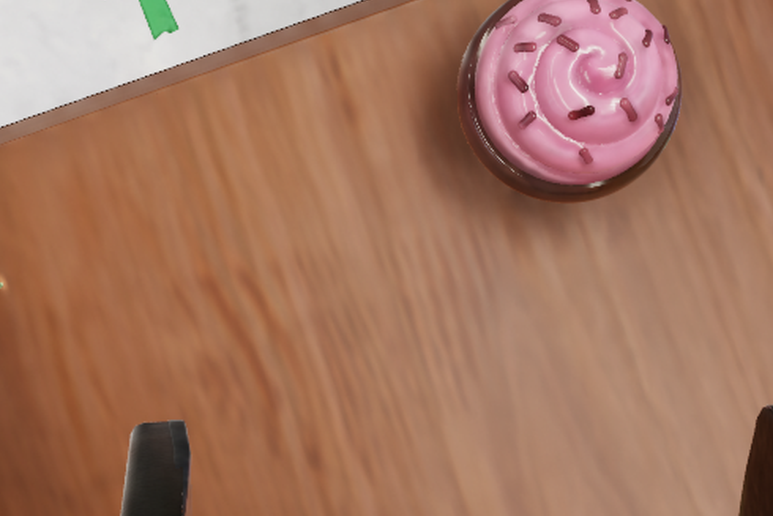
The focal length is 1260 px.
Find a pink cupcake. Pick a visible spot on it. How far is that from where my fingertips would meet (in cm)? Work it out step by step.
Where the fingertips would meet: pixel (454, 457), depth ≈ 17.1 cm
Pink cupcake: pixel (545, 97), depth ≈ 27.1 cm
Ahead = object depth − fingertip depth = 27.1 − 17.1 = 10.0 cm
Right of the fingertips ≈ 3.9 cm
Down from the fingertips ≈ -7.3 cm
Straight-line distance = √(ahead² + right² + down²) = √(10.0² + 3.9² + (-7.3)²) = 13.0 cm
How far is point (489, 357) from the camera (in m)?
0.315
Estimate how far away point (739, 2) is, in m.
0.316
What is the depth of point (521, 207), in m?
0.316
